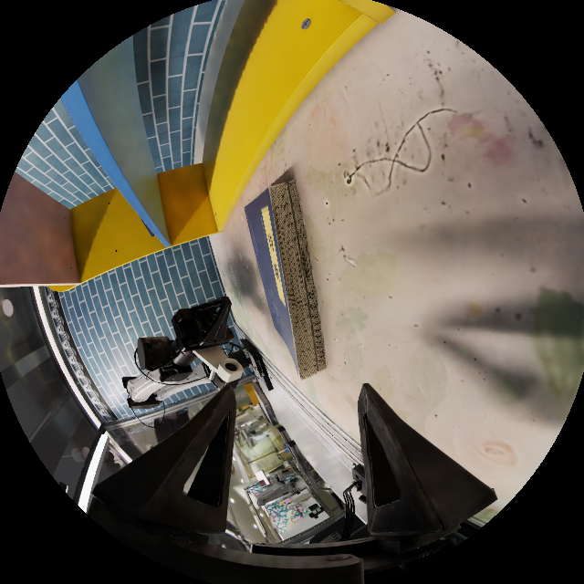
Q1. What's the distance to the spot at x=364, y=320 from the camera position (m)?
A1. The spot at x=364, y=320 sits about 0.137m away.

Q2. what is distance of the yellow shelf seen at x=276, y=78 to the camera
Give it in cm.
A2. Approximately 9.5cm.

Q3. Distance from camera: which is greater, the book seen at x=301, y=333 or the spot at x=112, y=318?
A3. The spot at x=112, y=318 is the more distant one.

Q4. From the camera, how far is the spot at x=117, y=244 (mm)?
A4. Maybe 358mm.

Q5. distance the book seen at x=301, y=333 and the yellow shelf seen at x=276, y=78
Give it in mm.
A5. Looks like 216mm.

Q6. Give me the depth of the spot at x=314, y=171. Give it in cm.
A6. It's 12.7cm away.

